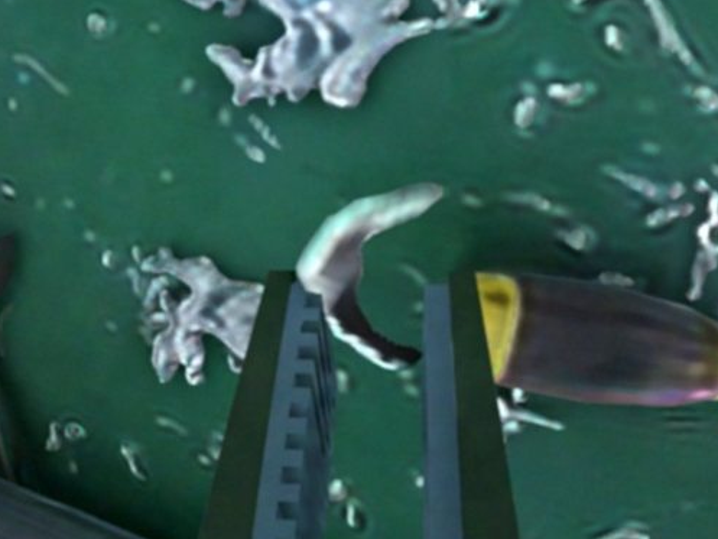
nearest pick (the spot at (382, 41), the spot at (289, 525)): The spot at (289, 525)
viewer distance to the spot at (286, 314): 8.3 centimeters
distance camera to the spot at (439, 536): 6.2 centimeters
the spot at (224, 276) depth (from camera): 17.9 centimeters
direct distance the spot at (286, 314)–the spot at (347, 85): 8.6 centimeters
camera range to the spot at (551, 283): 15.0 centimeters
camera range to the spot at (347, 85): 15.5 centimeters
the spot at (551, 283) → the spot at (224, 276) length: 8.3 centimeters
